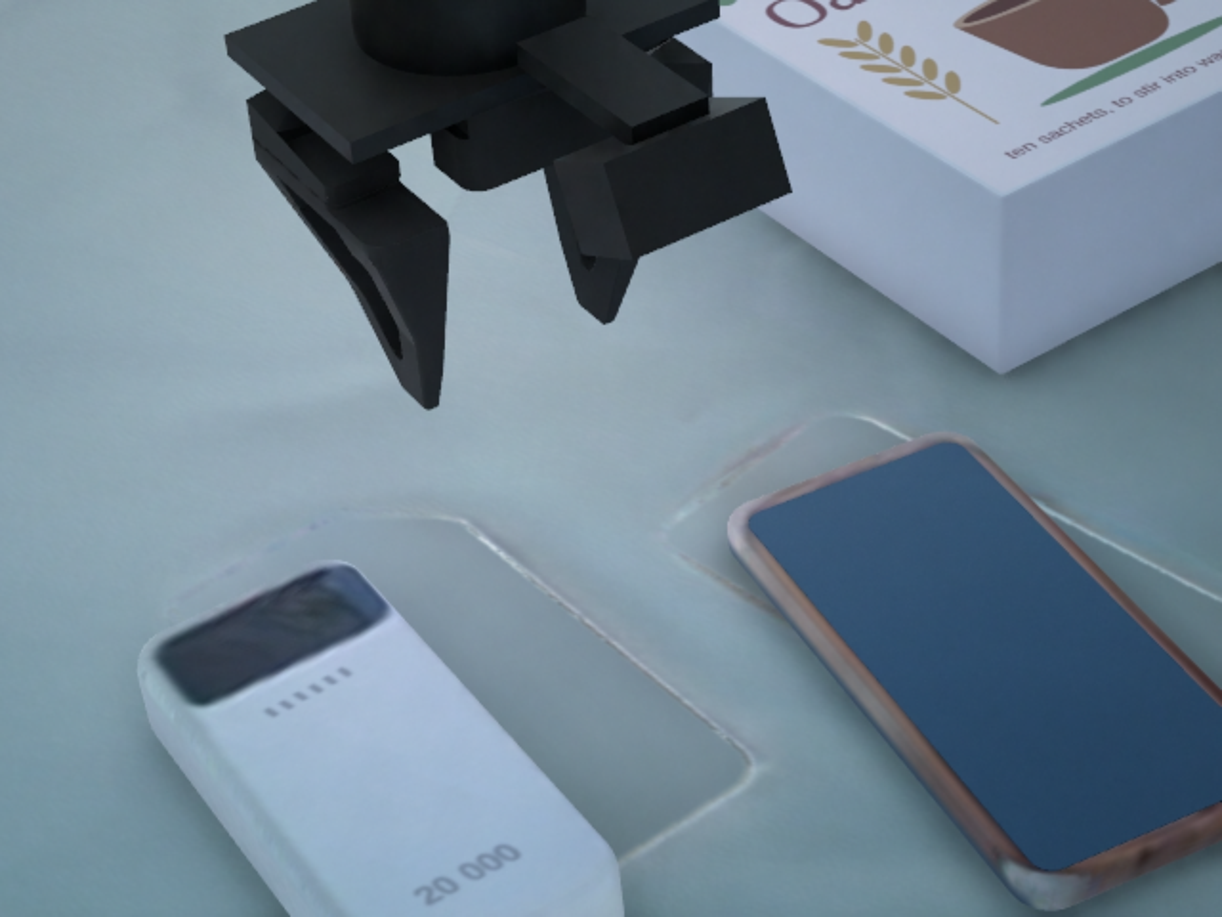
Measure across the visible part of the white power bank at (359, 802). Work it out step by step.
Real size: about 7.3 cm
Endpoints: (267, 886), (475, 697)
Size in the image = sqrt((475 - 267)^2 + (886 - 697)^2) = 281 px
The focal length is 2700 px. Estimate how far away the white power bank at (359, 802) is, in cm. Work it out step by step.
Distance from the camera = focal length * real size / size in the image = 2700 * 7.3 / 281 = 70.1 cm
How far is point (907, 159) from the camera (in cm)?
83.2
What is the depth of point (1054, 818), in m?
0.680
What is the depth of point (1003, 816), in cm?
68.3
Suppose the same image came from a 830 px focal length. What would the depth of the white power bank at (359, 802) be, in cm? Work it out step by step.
Distance from the camera = focal length * real size / size in the image = 830 * 7.3 / 281 = 21.6 cm
